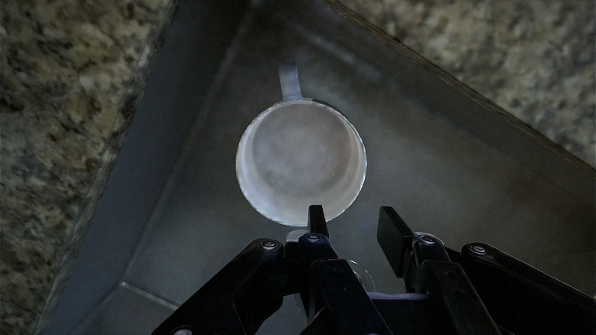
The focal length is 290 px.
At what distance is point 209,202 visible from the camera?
375 millimetres

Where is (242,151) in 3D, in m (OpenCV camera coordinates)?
(-0.052, -0.015, 0.276)

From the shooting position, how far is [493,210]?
369 mm

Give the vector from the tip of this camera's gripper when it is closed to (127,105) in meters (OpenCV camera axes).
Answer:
(-0.132, -0.067, 0.008)

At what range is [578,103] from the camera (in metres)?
0.166

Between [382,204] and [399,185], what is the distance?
0.103 feet

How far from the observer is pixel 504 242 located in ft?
1.252

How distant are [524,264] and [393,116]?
0.825 ft

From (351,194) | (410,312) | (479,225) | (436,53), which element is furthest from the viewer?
(479,225)

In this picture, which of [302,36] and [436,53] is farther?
[302,36]

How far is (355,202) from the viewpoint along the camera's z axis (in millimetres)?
371

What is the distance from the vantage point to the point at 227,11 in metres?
0.263

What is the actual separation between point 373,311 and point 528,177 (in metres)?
0.379

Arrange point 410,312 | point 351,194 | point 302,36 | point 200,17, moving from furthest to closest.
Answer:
1. point 302,36
2. point 351,194
3. point 200,17
4. point 410,312

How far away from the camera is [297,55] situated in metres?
0.321

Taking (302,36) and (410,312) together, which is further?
(302,36)

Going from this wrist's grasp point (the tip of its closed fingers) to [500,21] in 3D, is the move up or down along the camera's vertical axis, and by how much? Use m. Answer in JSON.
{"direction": "up", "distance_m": 0.107}

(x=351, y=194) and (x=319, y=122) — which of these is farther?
(x=319, y=122)

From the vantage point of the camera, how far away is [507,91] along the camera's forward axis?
0.540 ft

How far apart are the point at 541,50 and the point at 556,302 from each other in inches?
5.30

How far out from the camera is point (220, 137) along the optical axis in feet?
1.148

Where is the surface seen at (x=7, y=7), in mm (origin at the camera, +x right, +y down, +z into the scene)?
(-157, -86, 159)

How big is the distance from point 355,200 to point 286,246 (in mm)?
256

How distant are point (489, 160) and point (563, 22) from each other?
226 mm

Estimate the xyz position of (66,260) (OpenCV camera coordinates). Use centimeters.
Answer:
(-16.6, 6.7, 21.0)

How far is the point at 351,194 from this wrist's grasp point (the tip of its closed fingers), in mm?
112

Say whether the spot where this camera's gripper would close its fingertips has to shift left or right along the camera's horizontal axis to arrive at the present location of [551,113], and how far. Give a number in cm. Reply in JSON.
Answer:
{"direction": "right", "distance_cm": 11.5}
